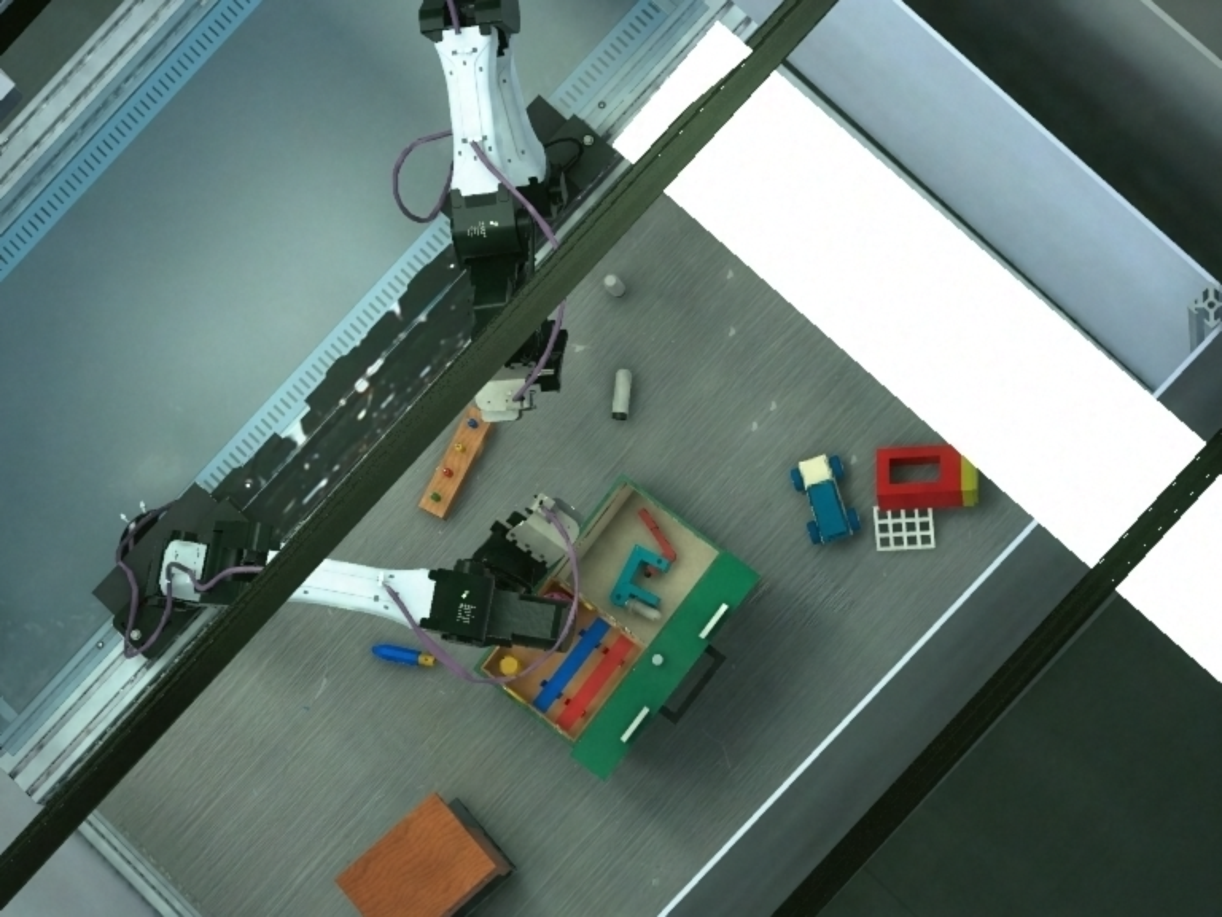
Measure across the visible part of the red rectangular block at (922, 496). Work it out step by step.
Actual size ≈ 11.4 cm
Edges: (876, 499), (978, 494)
Size in the image = sqrt((978 - 876)^2 + (499 - 494)^2) = 102 px
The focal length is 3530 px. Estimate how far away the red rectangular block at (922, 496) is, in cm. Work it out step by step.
Distance = focal length * actual size / size in the image = 3530 * 11.4 / 102 = 394.5 cm
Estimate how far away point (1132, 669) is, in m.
4.719
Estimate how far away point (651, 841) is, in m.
4.028
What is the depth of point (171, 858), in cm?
412.0
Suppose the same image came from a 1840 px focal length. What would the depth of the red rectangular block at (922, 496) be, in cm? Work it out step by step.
Distance = focal length * actual size / size in the image = 1840 * 11.4 / 102 = 205.6 cm
